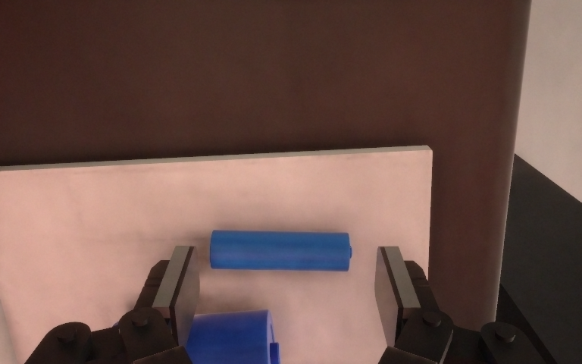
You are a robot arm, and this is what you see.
* **claw alignment to the spot at (92,138) (cm):** left 7.1, then up 4.2
* **the spot at (571,350) side-to-side offset relative to the gripper (cm):** right 18.0
* **finger alignment to the spot at (86,216) (cm):** left 7.4, then up 1.5
* **jaw tips to the spot at (92,138) forward along the tool axis (cm):** 2.3
* **remaining end effector advance to the spot at (86,216) (cm):** 1.2
